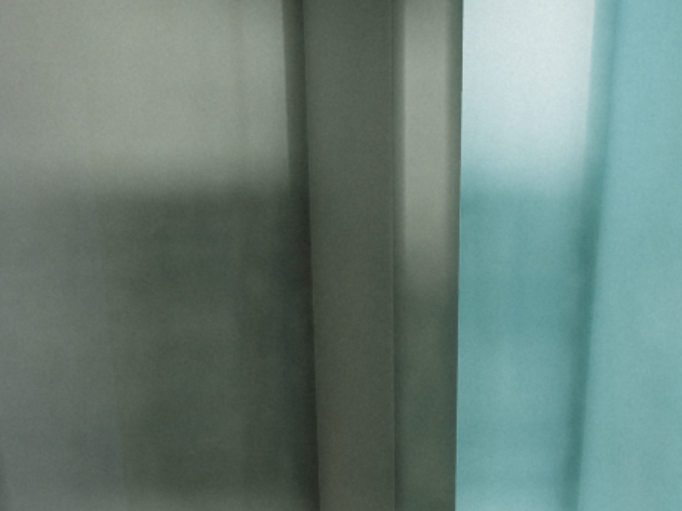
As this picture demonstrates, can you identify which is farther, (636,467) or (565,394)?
(565,394)

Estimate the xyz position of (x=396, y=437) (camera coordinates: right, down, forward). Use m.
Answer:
(0.008, 0.027, 0.140)

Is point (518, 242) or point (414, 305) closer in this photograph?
point (414, 305)

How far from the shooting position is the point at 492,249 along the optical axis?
19.0 cm

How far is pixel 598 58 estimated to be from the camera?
177 millimetres

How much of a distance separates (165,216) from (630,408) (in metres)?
0.095

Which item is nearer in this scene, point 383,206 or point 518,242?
point 383,206

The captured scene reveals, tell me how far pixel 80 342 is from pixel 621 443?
10.9 centimetres

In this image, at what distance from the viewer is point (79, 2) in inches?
6.85

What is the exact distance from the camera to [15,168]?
18.5cm

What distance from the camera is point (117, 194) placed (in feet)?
0.610

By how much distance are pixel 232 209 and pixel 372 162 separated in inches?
2.21

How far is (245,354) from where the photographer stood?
19.6cm

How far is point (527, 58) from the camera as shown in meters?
0.178

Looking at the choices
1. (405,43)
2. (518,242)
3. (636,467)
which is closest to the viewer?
(405,43)

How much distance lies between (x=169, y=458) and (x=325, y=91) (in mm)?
90

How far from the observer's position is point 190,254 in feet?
0.621

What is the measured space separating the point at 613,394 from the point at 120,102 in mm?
109

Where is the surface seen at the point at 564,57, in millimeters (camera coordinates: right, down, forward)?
(42, -38, 177)

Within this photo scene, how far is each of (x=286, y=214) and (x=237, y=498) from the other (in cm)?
6.5

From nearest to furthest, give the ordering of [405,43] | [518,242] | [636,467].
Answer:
[405,43] → [636,467] → [518,242]

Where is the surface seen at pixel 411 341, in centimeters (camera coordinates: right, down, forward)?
(1.0, 1.2, 13.4)

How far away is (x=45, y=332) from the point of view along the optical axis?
0.642ft
